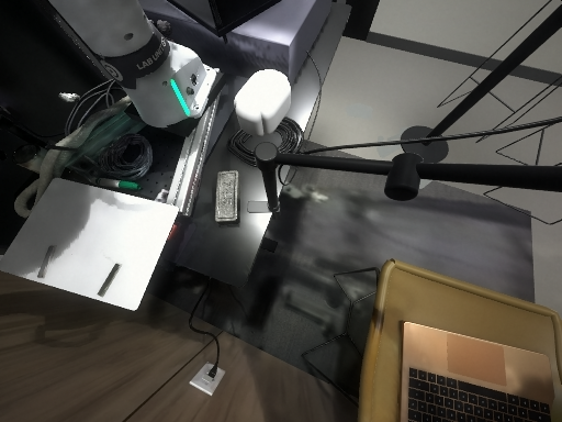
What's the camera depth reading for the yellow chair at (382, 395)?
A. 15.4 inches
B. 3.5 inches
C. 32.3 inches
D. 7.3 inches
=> A
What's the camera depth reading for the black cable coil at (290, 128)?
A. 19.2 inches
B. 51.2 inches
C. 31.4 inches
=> A
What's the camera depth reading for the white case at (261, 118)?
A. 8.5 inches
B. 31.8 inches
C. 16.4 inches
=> C
